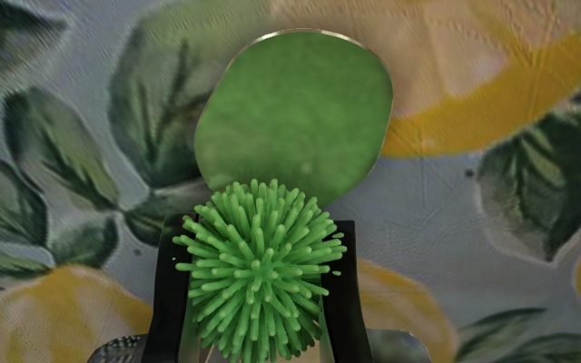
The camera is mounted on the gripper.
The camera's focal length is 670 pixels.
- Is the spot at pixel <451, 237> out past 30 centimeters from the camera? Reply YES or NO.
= NO.
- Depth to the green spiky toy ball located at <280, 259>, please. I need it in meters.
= 0.130
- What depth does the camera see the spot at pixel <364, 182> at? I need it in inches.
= 6.2
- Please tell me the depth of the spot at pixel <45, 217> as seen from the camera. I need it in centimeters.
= 16.5
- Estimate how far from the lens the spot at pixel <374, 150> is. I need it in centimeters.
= 13.3
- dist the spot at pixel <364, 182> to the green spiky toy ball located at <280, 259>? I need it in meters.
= 0.036
